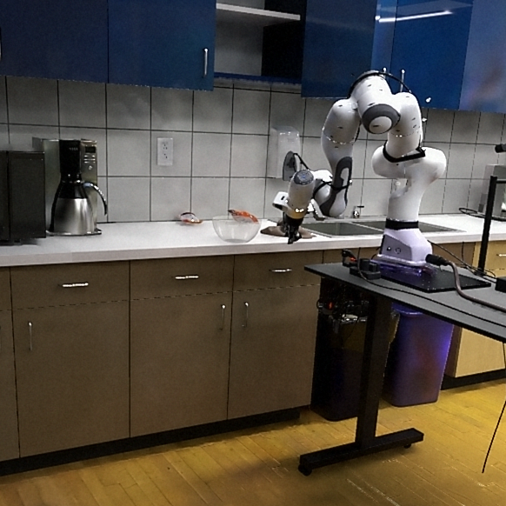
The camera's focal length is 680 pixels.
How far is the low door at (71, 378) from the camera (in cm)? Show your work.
Physical span ~ 41.8 cm
Edges: (15, 381), (128, 375)
Apparent span = sqrt((128 - 15)**2 + (381 - 375)**2) = 113 px
Depth = focal length * physical span / apparent span = 680 * 41.8 / 113 = 251.5 cm
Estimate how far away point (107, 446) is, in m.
2.765
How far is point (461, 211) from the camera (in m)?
4.036
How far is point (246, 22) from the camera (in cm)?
300.6
